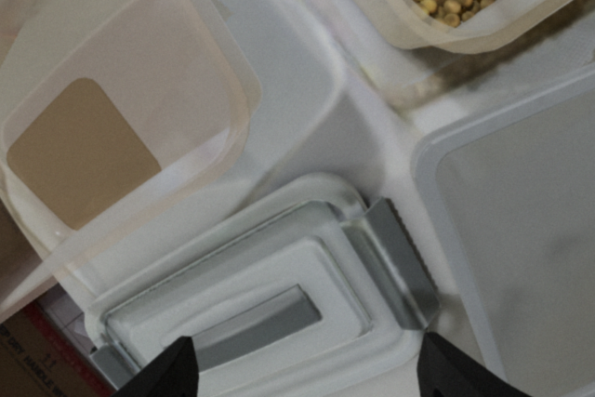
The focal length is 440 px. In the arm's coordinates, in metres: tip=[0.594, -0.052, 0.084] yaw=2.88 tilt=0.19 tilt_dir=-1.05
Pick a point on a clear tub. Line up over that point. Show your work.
Clear tub: pixel (19, 25)
Going straight down, the gripper lands at: (335, 187)
Gap right in the picture: about -0.174 m
Gap up in the picture: about 0.108 m
Picture right, in the arm's axes = (cos(yaw), sin(yaw)) = (cos(2.88), sin(2.88)) = (-0.966, 0.259)
Picture up, in the arm's axes = (-sin(yaw), cos(yaw)) = (-0.259, -0.966)
Move = gap right * picture right + gap up * picture up = -0.174 * (-0.966, 0.259) + 0.108 * (-0.259, -0.966) = (0.140, -0.149) m
Target = tip + move = (0.594, -0.052) + (0.140, -0.149) = (0.734, -0.201) m
Length of the move = sqrt(0.140^2 + (-0.149)^2) = 0.204 m
Lined up before the move (within 0.02 m)? 0.204 >= 0.02, so no
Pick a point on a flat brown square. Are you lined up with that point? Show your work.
Flat brown square: pixel (66, 139)
Going straight down, the gripper lands at: (335, 187)
Gap right in the picture: about -0.193 m
Gap up in the picture: about 0.030 m
Picture right, in the arm's axes = (cos(yaw), sin(yaw)) = (cos(2.88), sin(2.88)) = (-0.966, 0.259)
Picture up, in the arm's axes = (-sin(yaw), cos(yaw)) = (-0.259, -0.966)
Move = gap right * picture right + gap up * picture up = -0.193 * (-0.966, 0.259) + 0.030 * (-0.259, -0.966) = (0.179, -0.079) m
Target = tip + move = (0.594, -0.052) + (0.179, -0.079) = (0.773, -0.131) m
Length of the move = sqrt(0.179^2 + (-0.079)^2) = 0.196 m
Lined up (within 0.02 m)? 0.196 >= 0.02, so no
